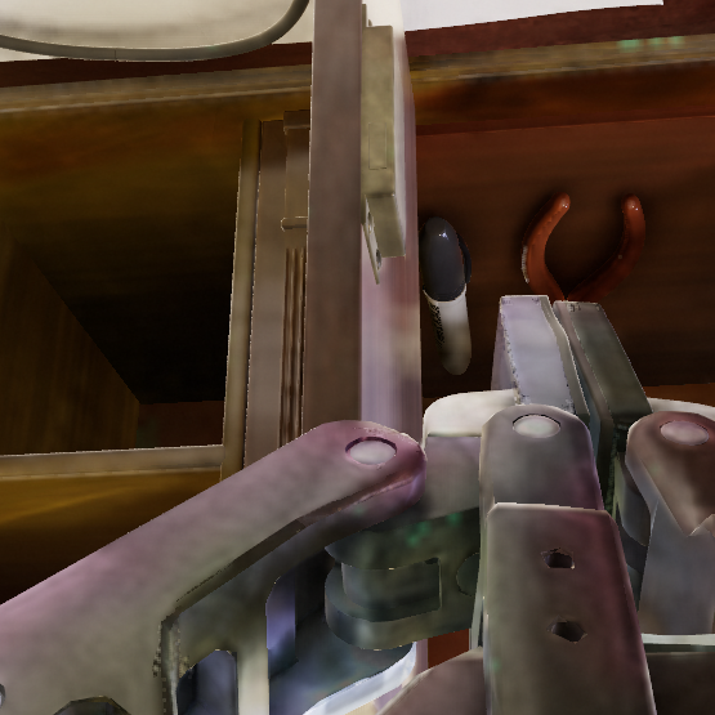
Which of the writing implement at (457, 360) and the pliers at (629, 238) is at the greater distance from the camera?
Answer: The writing implement
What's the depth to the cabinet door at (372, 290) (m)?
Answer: 0.230 meters
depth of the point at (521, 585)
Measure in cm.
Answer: 9.4 centimeters
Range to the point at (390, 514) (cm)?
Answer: 11.7 centimeters
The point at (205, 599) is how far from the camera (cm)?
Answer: 10.1 centimeters
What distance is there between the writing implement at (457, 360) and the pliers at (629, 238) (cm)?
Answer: 11.6 centimeters
